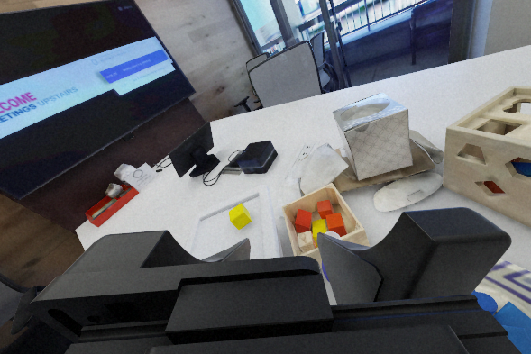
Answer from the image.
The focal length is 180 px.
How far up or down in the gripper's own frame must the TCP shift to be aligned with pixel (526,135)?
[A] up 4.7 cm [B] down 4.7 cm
A
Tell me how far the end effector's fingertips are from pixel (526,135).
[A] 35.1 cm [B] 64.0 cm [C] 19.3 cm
A
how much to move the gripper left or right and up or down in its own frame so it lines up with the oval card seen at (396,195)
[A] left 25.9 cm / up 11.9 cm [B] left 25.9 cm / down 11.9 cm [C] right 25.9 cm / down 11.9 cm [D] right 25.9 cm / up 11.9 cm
C
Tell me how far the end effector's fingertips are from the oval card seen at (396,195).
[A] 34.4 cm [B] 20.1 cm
A
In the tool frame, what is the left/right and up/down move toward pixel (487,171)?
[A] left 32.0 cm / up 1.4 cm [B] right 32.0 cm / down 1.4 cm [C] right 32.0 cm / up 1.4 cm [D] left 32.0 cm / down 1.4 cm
B
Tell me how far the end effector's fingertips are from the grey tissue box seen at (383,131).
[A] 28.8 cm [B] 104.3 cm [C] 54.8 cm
A
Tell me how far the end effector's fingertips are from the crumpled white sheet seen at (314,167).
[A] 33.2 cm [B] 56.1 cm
A
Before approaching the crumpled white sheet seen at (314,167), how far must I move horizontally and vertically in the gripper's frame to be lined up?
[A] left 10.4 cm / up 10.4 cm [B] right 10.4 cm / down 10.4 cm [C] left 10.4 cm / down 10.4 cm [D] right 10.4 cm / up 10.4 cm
B
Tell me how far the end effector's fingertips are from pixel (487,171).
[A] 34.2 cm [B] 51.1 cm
A
